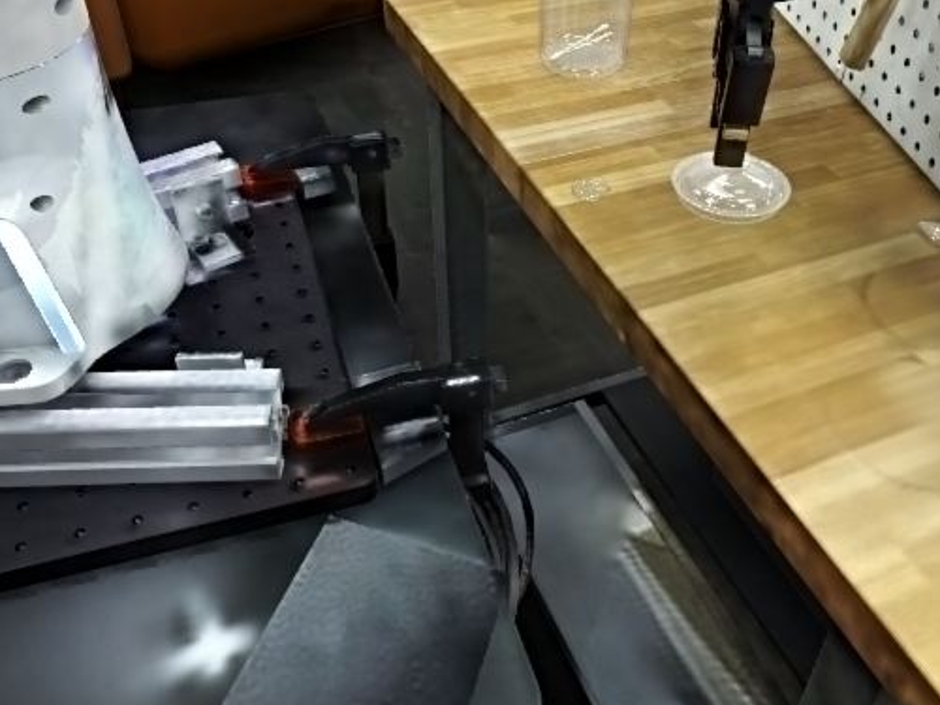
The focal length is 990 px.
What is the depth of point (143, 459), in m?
0.483
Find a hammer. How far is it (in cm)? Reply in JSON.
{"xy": [852, 49], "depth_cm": 76.7}
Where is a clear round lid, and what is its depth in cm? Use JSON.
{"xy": [694, 177], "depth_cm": 77.4}
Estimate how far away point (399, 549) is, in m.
0.477
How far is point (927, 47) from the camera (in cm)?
80.0
